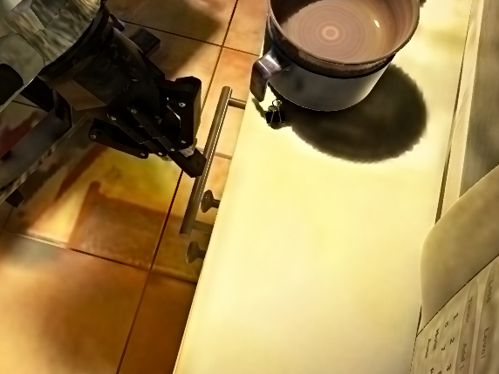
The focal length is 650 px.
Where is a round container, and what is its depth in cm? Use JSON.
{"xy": [340, 27], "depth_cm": 53.1}
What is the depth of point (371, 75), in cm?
49.9
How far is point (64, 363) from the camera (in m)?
1.376
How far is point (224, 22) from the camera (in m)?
1.836
